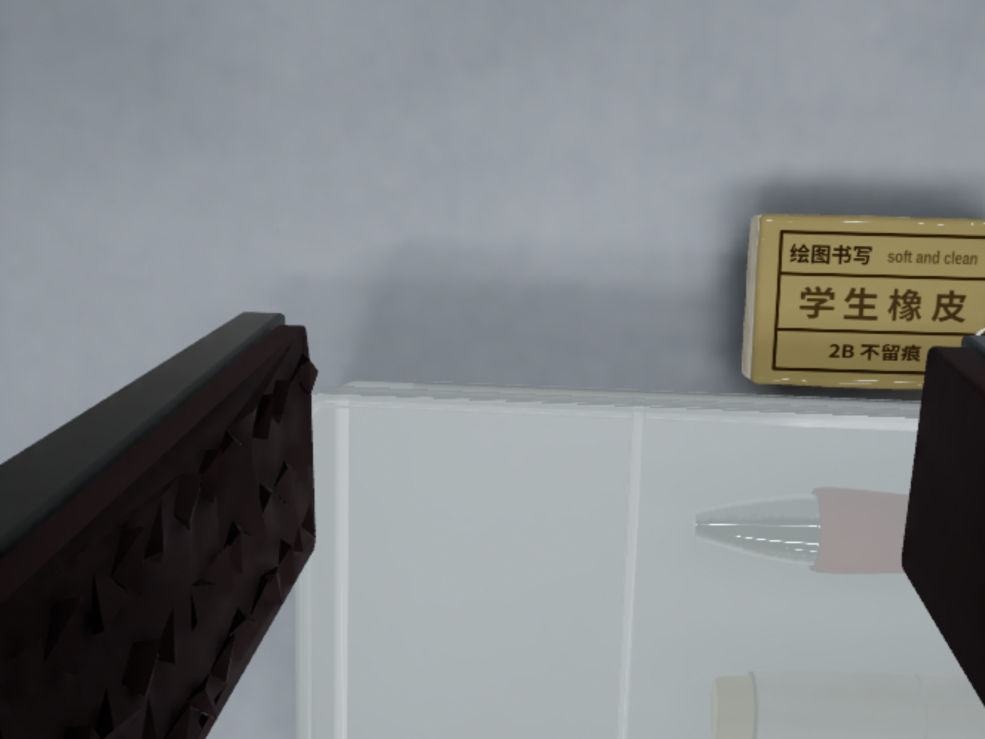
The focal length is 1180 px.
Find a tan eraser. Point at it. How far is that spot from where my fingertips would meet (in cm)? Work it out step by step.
Where the fingertips would meet: pixel (617, 448), depth: about 9.8 cm
Tan eraser: pixel (855, 282), depth: about 15.3 cm
Forward = object depth - fingertip depth = 15.3 - 9.8 = 5.5 cm
Right of the fingertips: about 3.3 cm
Down from the fingertips: about -2.2 cm
Distance = sqrt(forward^2 + right^2 + down^2) = sqrt(5.5^2 + 3.3^2 + (-2.2)^2) = 6.8 cm
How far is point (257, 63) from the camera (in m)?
0.16
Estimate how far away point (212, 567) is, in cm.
7.1
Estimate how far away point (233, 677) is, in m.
0.08
